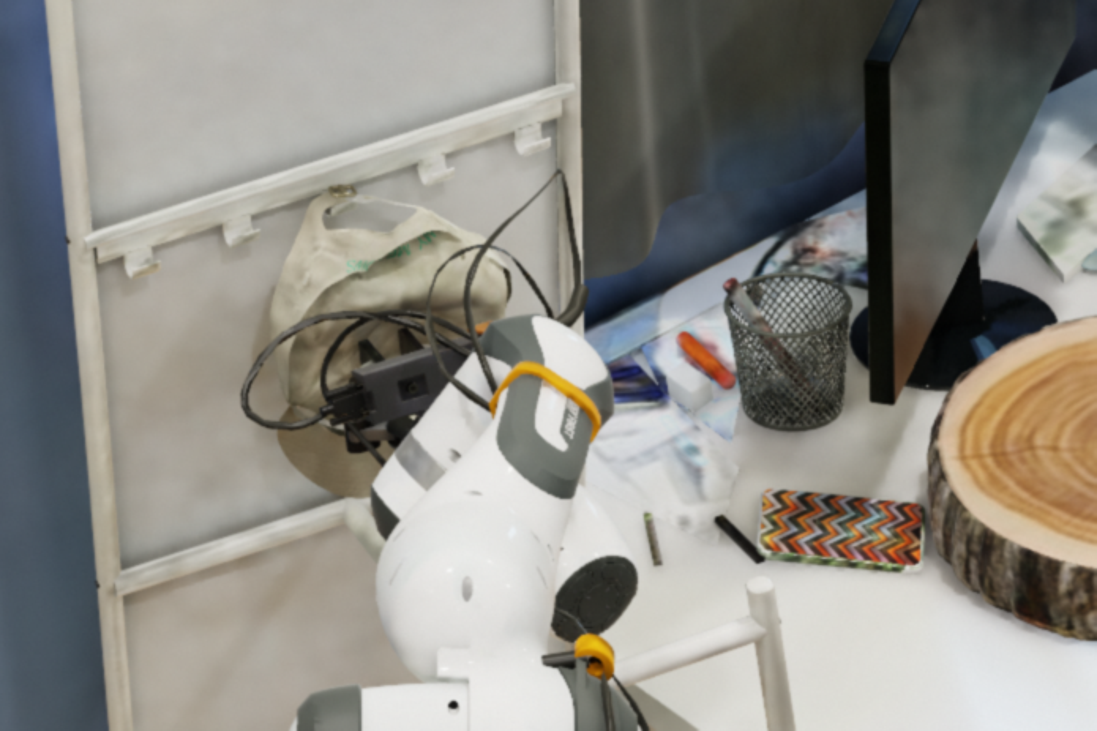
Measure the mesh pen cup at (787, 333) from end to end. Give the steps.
Physical size ≈ 13.0 cm
Endpoints: (787, 271), (787, 432)
Size in the image = 432 - 271 = 161 px
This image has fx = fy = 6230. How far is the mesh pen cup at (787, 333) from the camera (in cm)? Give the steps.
Distance = focal length · physical size / size in the image = 6230 · 13.0 / 161 = 503.0 cm
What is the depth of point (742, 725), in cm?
471.5
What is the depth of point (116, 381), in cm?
441.9
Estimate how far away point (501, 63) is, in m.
4.386
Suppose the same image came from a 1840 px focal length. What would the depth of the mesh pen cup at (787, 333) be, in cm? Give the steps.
Distance = focal length · physical size / size in the image = 1840 · 13.0 / 161 = 148.6 cm
